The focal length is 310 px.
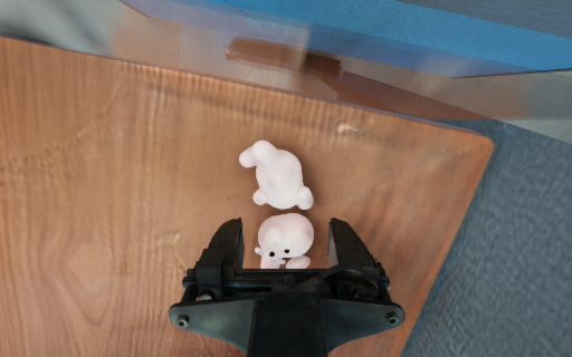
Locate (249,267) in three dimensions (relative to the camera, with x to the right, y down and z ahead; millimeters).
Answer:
(-29, 71, 251)

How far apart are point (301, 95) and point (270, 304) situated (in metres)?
0.13

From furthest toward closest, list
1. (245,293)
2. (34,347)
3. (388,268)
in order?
(34,347), (388,268), (245,293)

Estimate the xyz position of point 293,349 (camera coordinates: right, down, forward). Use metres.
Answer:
(0.003, 0.060, 0.110)

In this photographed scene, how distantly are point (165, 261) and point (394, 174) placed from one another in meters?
0.19

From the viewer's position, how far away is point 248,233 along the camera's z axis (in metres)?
0.24

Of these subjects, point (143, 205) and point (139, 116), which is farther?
point (143, 205)

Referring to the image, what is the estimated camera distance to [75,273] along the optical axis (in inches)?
9.90

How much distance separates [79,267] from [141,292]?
51 mm

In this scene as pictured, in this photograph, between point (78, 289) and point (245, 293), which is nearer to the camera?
point (245, 293)

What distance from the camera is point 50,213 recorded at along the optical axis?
230 mm

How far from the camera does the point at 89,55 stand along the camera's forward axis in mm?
190

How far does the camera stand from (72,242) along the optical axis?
240 mm

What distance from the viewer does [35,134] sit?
208 mm

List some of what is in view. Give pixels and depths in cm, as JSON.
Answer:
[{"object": "plush animal", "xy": [274, 175], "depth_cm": 19.2}]

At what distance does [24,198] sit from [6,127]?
52 mm

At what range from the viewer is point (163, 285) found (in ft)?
0.84

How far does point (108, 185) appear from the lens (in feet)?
0.73
